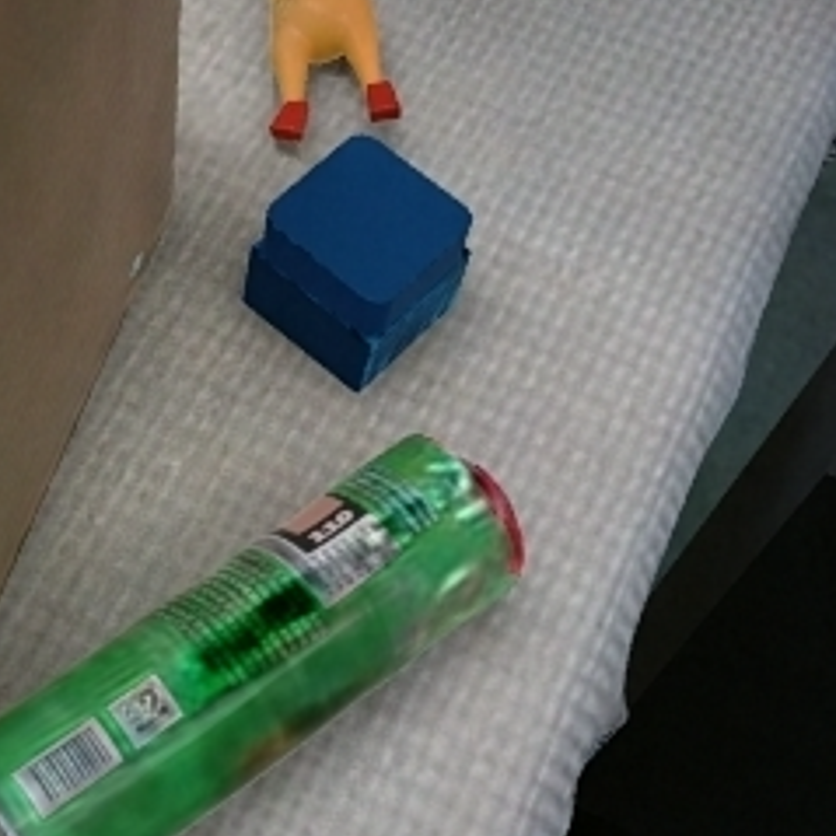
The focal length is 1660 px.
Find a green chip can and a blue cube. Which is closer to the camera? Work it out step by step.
Green chip can: at (288, 631), depth ≈ 54.4 cm
Blue cube: at (344, 281), depth ≈ 62.2 cm
Comparison: 54.4 < 62.2
Closer: green chip can
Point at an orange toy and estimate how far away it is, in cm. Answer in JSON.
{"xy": [327, 15], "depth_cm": 72.5}
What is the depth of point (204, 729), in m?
0.529
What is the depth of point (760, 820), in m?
0.946
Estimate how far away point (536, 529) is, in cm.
64.7
